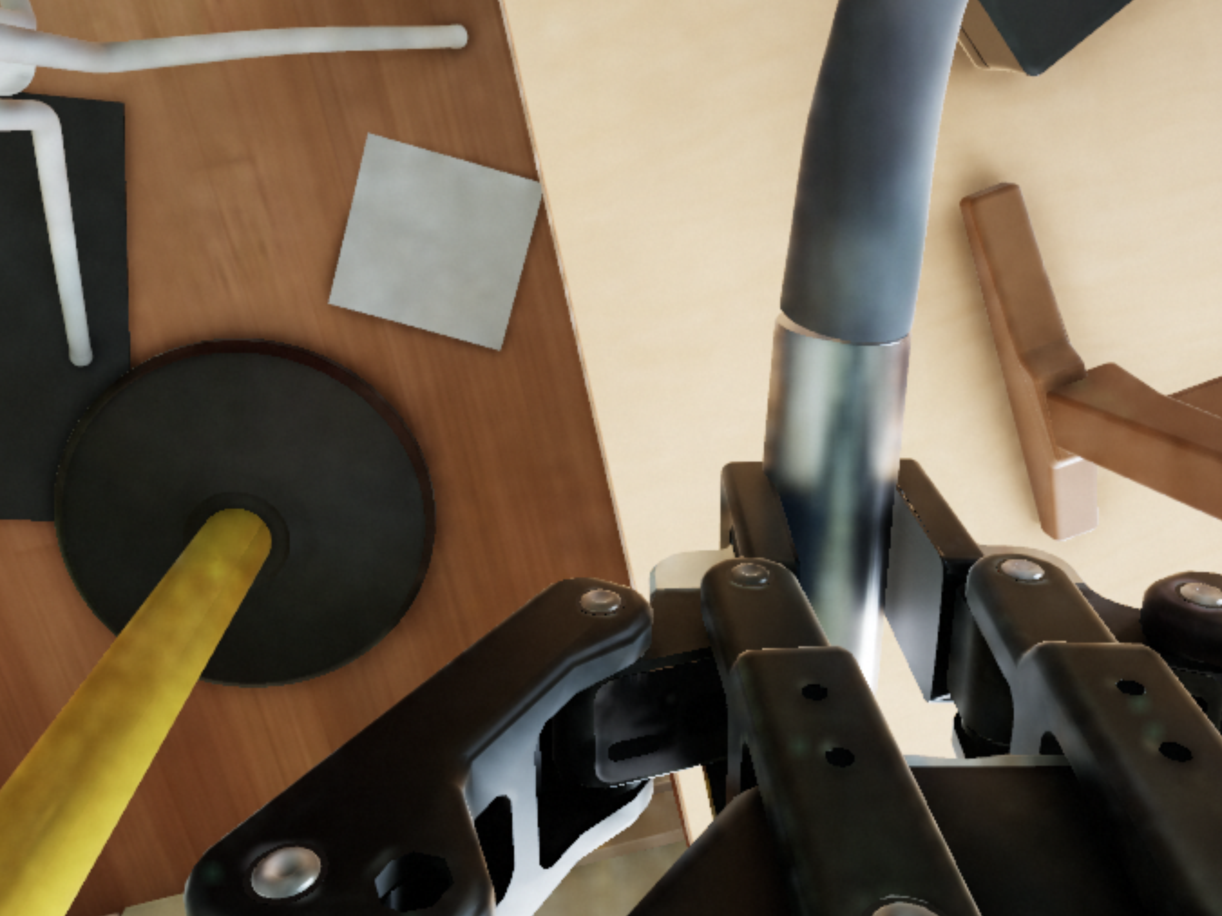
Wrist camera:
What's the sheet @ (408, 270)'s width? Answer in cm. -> 16.4 centimeters
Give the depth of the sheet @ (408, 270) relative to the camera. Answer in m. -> 0.960 meters
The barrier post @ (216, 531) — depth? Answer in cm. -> 89.0 centimeters
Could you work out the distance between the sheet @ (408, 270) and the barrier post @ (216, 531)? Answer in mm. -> 286 millimeters
